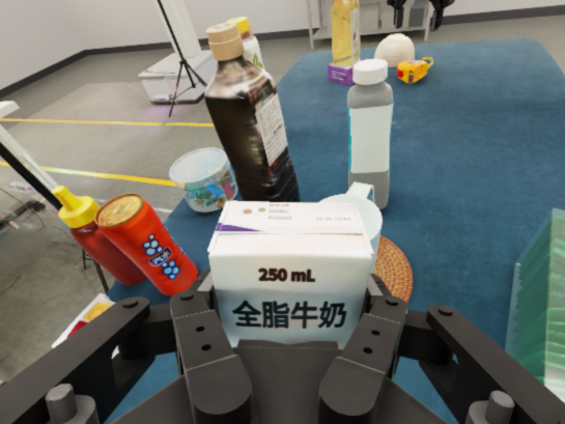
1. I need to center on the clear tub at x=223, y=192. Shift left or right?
The answer is left.
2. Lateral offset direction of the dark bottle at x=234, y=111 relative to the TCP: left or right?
Going by the photo, left.
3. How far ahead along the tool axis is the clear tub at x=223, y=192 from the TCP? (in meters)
The clear tub at x=223, y=192 is 0.354 m ahead.
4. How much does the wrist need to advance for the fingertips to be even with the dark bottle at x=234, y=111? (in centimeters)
Roughly 18.6 cm ahead of the tips.
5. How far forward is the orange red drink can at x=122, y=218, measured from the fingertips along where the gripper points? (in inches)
Approx. 6.2 in.
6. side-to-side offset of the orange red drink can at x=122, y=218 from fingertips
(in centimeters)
18.1 cm to the left to line up with the orange red drink can at x=122, y=218.
